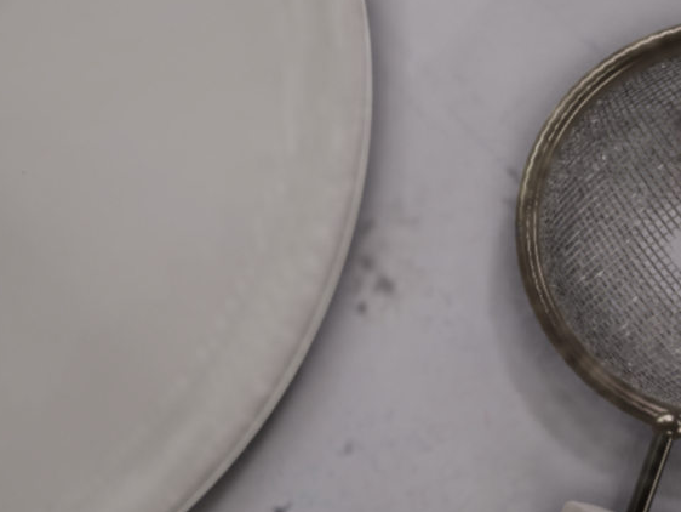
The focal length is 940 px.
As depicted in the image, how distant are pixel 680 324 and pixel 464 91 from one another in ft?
0.18

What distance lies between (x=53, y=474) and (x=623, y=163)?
113mm

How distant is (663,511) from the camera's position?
161mm

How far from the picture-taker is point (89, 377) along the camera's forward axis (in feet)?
0.54

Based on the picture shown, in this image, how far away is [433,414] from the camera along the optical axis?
167 millimetres

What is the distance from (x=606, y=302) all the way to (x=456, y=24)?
5.8 cm

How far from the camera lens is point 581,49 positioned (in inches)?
6.80

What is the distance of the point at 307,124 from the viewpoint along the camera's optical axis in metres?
0.17

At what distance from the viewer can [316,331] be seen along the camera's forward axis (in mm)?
170

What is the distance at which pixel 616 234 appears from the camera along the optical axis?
6.60 inches

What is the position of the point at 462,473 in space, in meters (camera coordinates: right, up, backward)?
(0.021, -0.038, -0.165)

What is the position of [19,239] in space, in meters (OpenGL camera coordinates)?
(-0.058, 0.003, -0.169)

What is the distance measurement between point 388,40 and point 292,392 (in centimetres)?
6.8

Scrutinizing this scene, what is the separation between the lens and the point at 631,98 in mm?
170

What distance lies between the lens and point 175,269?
16.5cm

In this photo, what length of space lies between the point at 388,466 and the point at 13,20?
4.22 inches

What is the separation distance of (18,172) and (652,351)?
0.12m

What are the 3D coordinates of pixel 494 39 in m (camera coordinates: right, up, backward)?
(0.028, 0.040, -0.175)
